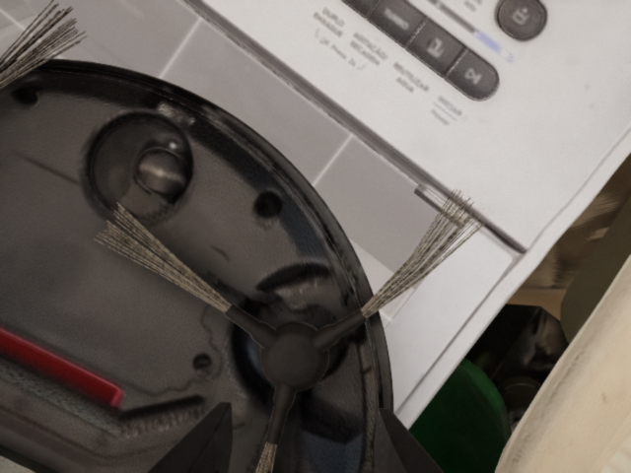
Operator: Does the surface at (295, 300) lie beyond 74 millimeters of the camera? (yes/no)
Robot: yes
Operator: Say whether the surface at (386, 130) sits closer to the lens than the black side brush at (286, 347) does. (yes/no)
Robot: no
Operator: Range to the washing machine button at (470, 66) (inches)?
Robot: approx. 8.7 inches
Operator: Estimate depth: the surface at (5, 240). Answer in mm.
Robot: approx. 161 millimeters
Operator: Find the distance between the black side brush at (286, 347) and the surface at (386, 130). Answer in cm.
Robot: approx. 13.6 centimeters
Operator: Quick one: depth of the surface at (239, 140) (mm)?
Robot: approx. 171 millimeters
